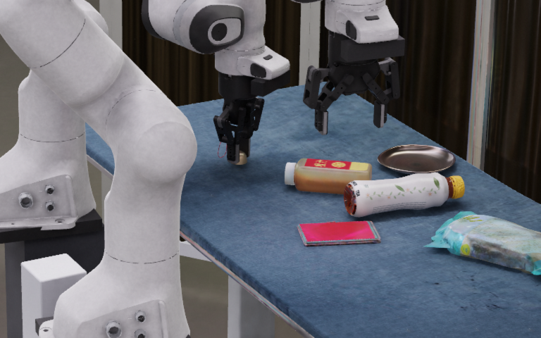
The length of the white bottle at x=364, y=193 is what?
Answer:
It measures roughly 0.6 feet.
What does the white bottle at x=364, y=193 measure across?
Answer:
Maybe 0.2 feet.
